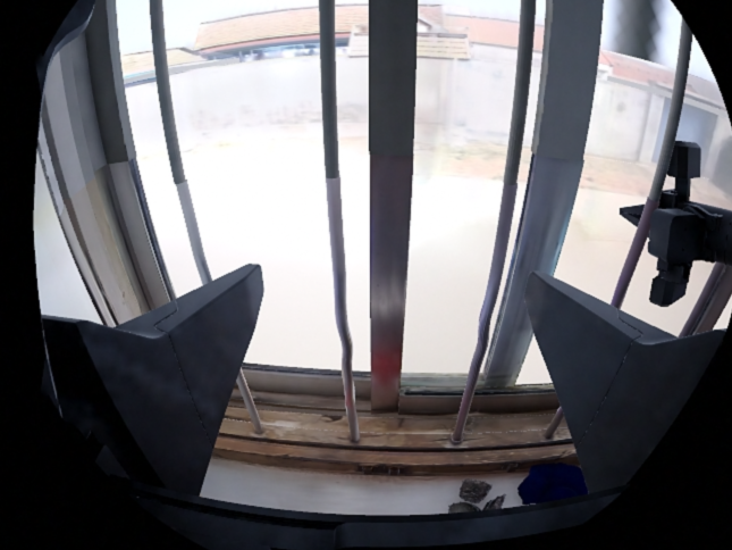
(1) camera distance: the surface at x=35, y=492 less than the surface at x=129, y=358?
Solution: yes
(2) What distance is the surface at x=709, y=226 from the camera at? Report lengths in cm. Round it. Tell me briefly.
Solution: Somewhere near 26 cm.
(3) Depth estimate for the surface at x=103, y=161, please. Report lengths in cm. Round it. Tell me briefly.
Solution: About 44 cm.
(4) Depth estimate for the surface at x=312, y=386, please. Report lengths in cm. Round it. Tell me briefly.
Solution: Estimated at 66 cm.
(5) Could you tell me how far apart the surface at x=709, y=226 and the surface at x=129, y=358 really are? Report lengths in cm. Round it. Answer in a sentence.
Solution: It comes to 43 cm.
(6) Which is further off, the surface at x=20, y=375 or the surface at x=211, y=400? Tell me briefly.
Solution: Farther: the surface at x=211, y=400
